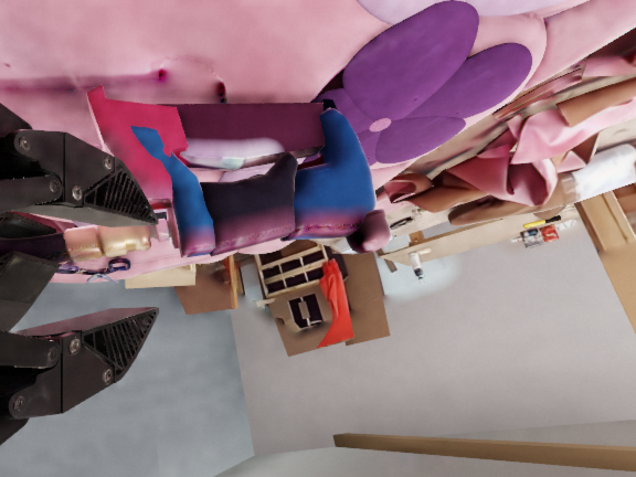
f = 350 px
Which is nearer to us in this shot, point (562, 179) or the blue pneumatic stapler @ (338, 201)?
The blue pneumatic stapler @ (338, 201) is closer to the camera.

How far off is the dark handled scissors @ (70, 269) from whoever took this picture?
About 23.8 inches.

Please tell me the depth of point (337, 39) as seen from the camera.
Depth: 10.0 inches.

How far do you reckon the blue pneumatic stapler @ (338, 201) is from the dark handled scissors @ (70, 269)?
About 22.8 inches apart.

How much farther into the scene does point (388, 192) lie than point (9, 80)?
The gap is 25.0 inches.

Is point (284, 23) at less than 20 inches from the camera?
yes

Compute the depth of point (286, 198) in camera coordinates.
10.0 inches or so.

